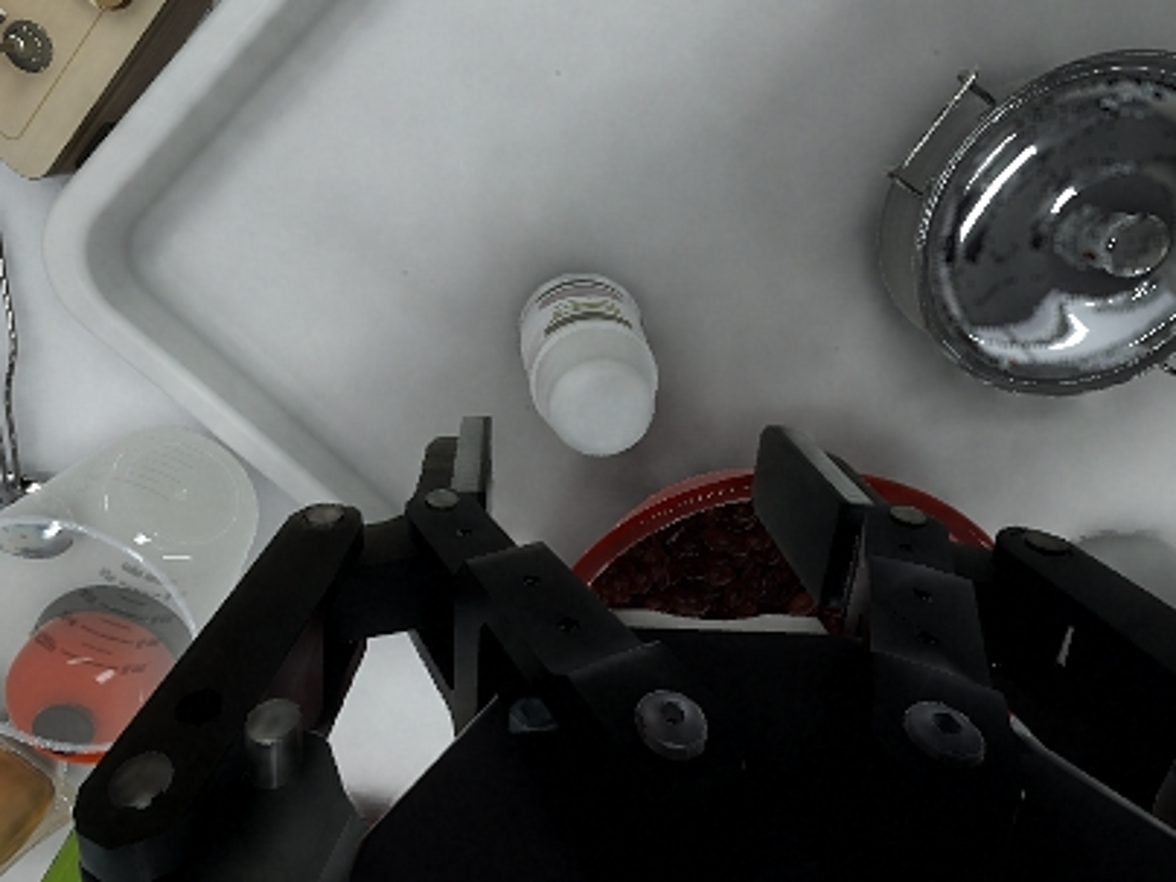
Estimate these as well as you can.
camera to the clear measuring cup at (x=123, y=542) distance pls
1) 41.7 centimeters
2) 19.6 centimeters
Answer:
2)
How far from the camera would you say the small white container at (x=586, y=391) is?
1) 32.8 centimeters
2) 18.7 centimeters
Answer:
2)
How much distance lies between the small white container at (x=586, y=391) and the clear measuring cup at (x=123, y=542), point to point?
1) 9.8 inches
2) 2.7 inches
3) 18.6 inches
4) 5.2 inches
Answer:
4)
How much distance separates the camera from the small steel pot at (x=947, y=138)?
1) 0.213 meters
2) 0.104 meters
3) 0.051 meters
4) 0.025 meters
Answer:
1)
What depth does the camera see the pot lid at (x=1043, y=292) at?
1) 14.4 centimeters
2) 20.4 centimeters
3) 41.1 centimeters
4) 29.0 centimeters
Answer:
2)
